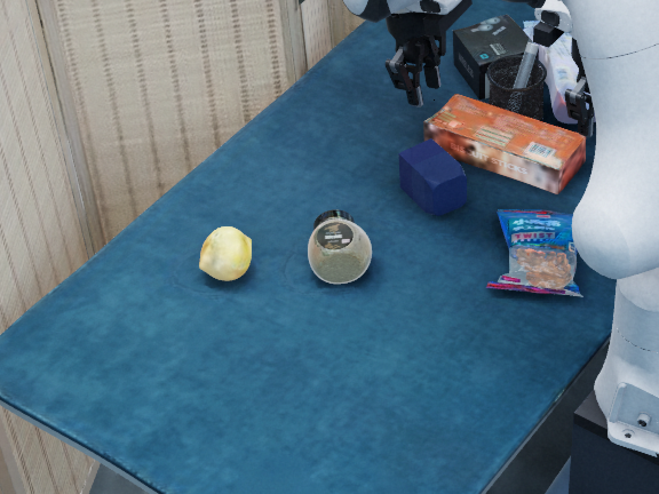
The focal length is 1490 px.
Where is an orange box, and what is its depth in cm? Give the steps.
Location: (565, 151)
Edges: (431, 117), (580, 168)
Apparent span = sqrt((580 - 431)^2 + (168 - 117)^2) = 157 px
Actual span: about 23.7 cm
Depth = focal length * actual span / apparent span = 1490 * 23.7 / 157 = 224.9 cm
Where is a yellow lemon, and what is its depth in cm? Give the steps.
Location: (225, 241)
Edges: (214, 277), (238, 229)
Apparent span = sqrt((238 - 214)^2 + (277 - 229)^2) = 54 px
Actual span: about 7.7 cm
Depth = focal length * actual span / apparent span = 1490 * 7.7 / 54 = 212.5 cm
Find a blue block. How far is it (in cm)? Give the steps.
Location: (447, 191)
Edges: (405, 151), (460, 206)
Apparent span = sqrt((460 - 405)^2 + (206 - 151)^2) = 78 px
Actual span: about 11.7 cm
Depth = focal length * actual span / apparent span = 1490 * 11.7 / 78 = 223.5 cm
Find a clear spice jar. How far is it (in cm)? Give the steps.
Location: (340, 245)
Edges: (339, 218), (339, 283)
Apparent span = 283 - 218 = 65 px
Actual span: about 9.2 cm
Depth = focal length * actual span / apparent span = 1490 * 9.2 / 65 = 210.9 cm
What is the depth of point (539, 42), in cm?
207.9
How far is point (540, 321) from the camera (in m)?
2.04
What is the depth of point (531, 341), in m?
2.01
